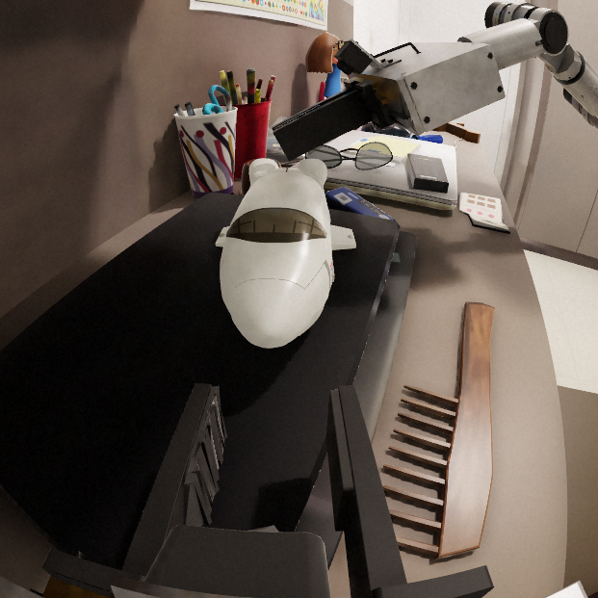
The displacement from the fingertips to the wooden comb at pixel column 476, row 429 in the end-effector frame is 0.115 m to the right, 0.050 m down and 0.029 m forward.
The image puts the sunglasses at pixel column 328, row 155 at a depth of 0.499 m.
Counting only the direction the gripper points, the black handheld gadget at pixel column 421, row 177 is ahead of the jaw tips by 0.351 m.
Relative to the end effector, the sunglasses at pixel column 328, row 155 falls on the right.
Measured sideways from the fingers, the position of the black handheld gadget at pixel column 421, row 177 is 0.178 m to the right.
Along the gripper's pointing direction, the spot at column 166, row 194 lies ahead of the fingertips by 0.366 m.
In the gripper's camera frame, the direction toward the sunglasses at pixel column 328, row 155 is up.
Projected onto the approach axis, the distance from the fingertips to the spot at column 286, row 346 comes to 0.081 m.
